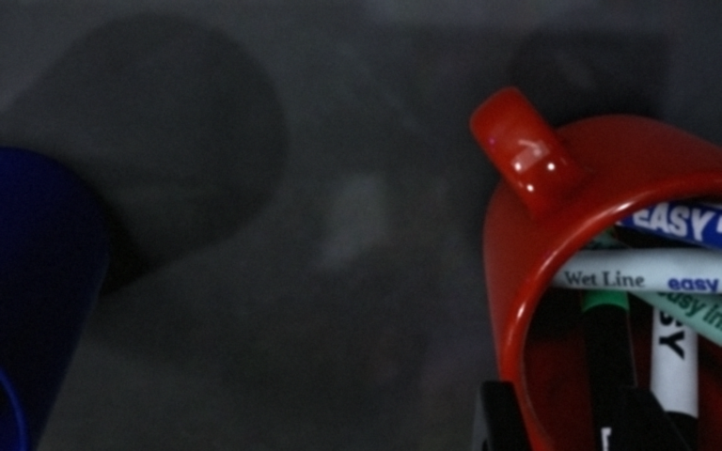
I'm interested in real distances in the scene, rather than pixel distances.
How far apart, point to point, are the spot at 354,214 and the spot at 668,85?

About 0.106 meters, straight-line.

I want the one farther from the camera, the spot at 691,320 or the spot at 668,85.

That's the spot at 668,85.

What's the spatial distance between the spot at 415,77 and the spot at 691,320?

Approximately 0.106 meters.

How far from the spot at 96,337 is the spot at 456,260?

Roughly 0.126 meters in a straight line.

